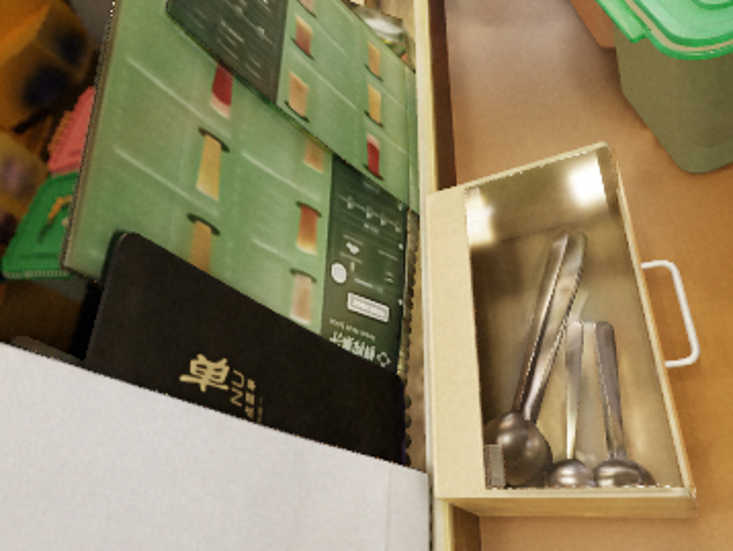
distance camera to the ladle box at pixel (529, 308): 22 inches
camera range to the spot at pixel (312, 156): 25 inches
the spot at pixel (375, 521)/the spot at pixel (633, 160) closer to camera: the spot at pixel (375, 521)
